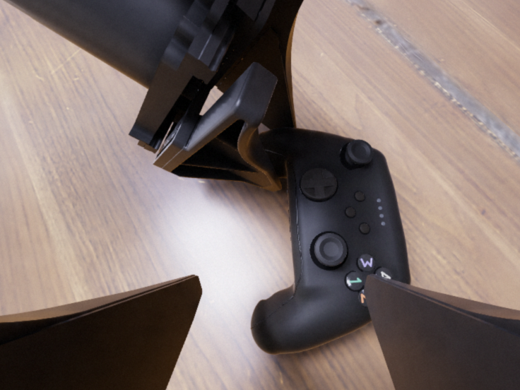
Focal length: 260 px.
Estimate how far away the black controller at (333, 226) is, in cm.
16.5
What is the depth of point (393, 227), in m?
0.160
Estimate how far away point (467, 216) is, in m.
0.210
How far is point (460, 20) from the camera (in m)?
0.282
